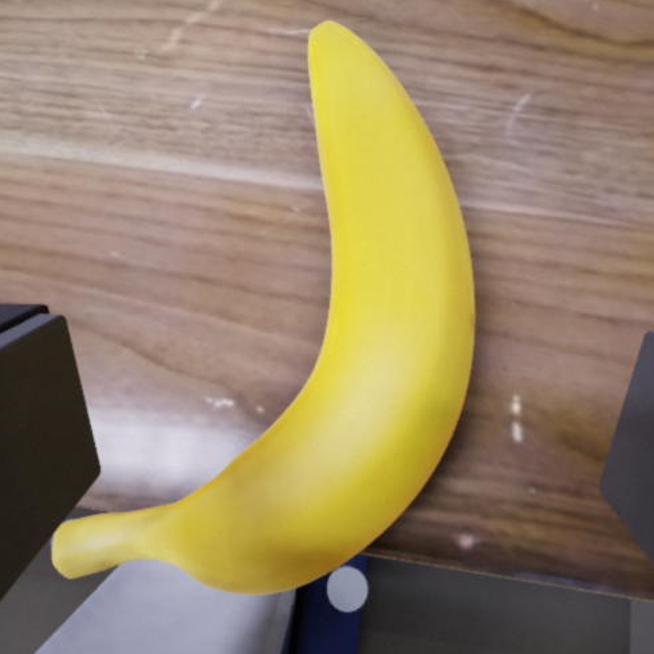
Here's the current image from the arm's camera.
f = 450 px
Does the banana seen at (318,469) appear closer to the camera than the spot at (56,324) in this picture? no
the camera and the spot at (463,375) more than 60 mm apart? yes
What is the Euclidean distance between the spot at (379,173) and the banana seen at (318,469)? ~71 mm
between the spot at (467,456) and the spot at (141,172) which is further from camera the spot at (141,172)
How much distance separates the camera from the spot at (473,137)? ~152 mm
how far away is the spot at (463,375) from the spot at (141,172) ~124 mm
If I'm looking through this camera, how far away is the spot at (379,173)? ~110 mm
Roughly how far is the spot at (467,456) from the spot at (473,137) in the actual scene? ~105 mm
